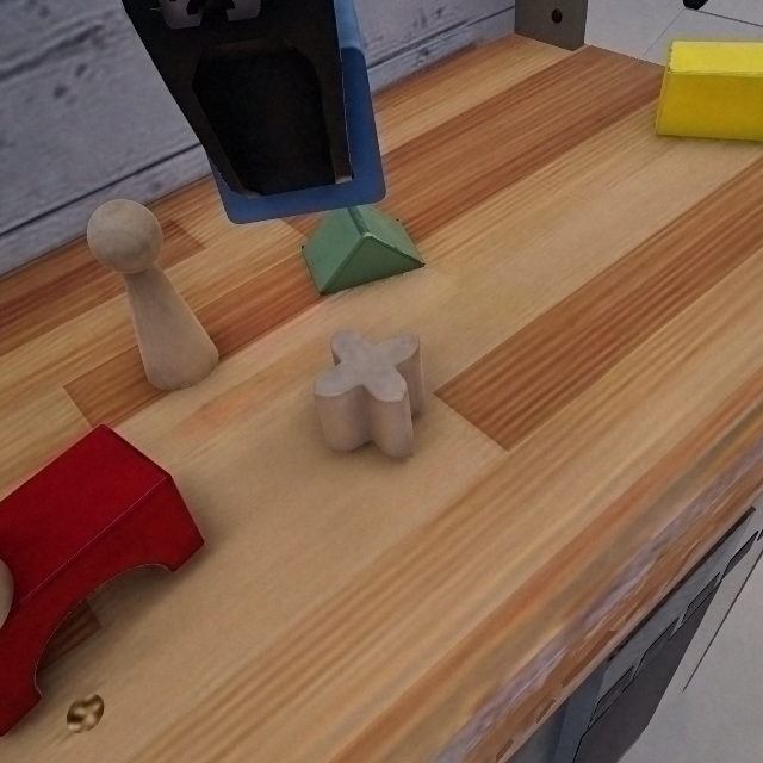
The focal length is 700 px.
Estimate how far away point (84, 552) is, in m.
0.153
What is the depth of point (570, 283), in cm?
24.1
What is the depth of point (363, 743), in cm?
14.9
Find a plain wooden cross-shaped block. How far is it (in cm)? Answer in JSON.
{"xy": [385, 403], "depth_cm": 18.0}
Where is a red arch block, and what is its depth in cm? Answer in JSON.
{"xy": [93, 497], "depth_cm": 16.2}
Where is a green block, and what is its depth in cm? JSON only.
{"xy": [347, 250], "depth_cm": 24.4}
